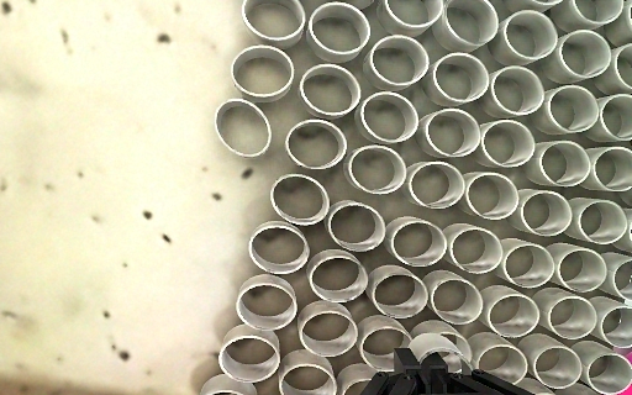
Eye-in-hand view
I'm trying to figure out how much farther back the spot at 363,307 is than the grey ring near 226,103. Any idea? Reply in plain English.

by 1.4 inches

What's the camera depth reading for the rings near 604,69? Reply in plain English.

Approximately 9.0 inches.

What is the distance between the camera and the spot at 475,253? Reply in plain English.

The spot at 475,253 sits about 9.7 inches away.

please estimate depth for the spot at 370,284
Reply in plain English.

About 9.0 inches from the camera.

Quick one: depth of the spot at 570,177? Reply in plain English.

About 9.6 inches from the camera.

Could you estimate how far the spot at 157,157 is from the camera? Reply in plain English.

Looks like 8.7 inches.

